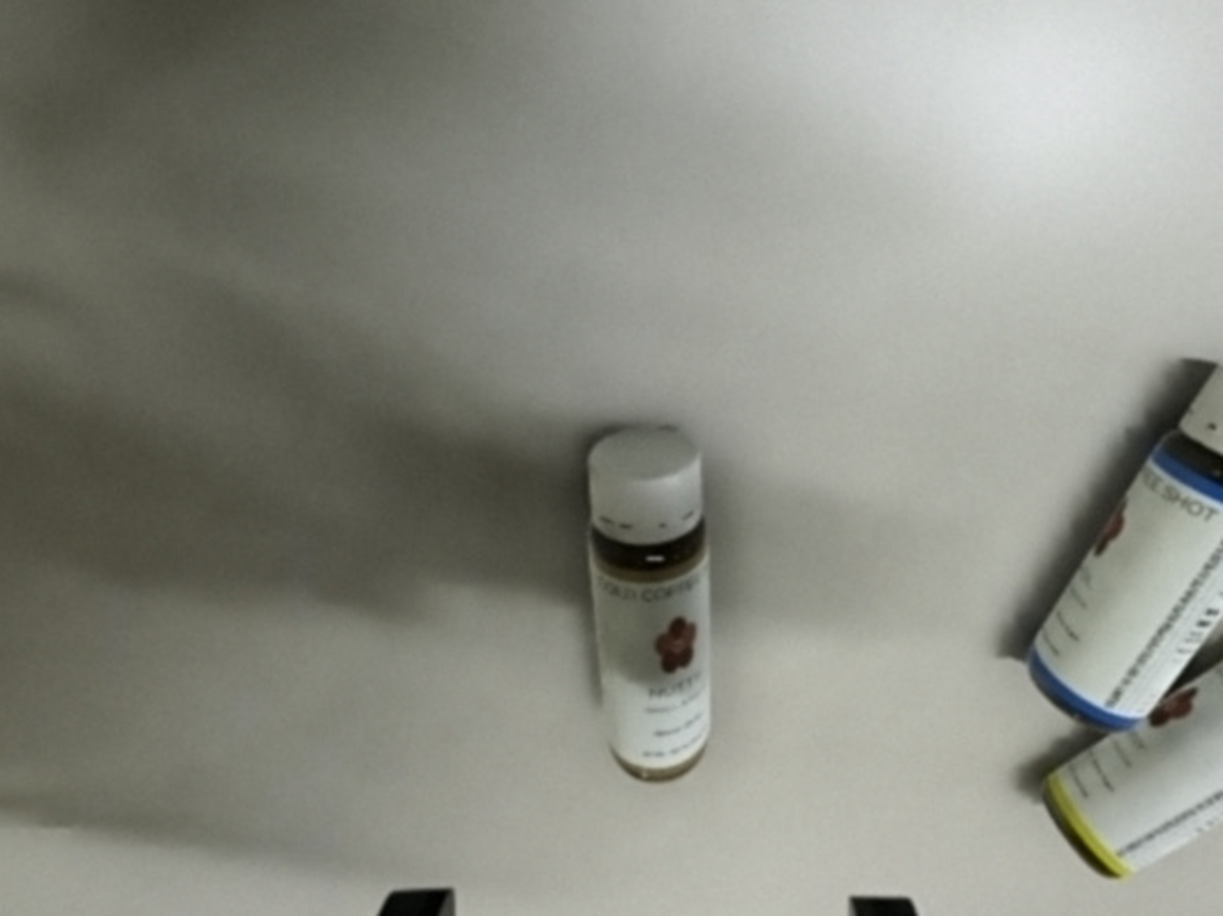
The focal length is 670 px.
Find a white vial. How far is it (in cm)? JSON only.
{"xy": [657, 616], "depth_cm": 12.9}
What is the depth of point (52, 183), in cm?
12.0
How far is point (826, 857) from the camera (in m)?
0.194
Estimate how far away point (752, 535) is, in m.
0.150
